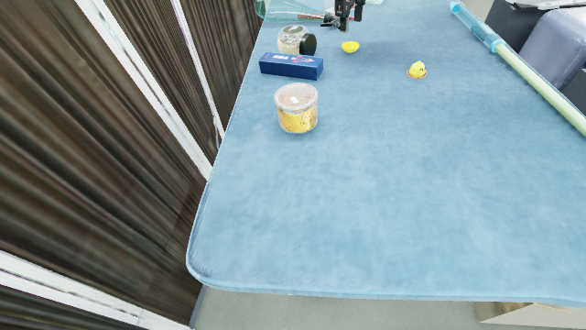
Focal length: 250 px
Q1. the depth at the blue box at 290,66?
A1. 0.622 m.

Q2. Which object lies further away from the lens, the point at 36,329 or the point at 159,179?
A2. The point at 159,179.

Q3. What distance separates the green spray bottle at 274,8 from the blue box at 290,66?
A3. 0.349 m.

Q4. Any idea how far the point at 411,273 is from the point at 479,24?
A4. 0.729 m.

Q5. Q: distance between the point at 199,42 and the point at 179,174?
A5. 0.650 m.

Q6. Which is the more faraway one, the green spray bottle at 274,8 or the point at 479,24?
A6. The green spray bottle at 274,8.

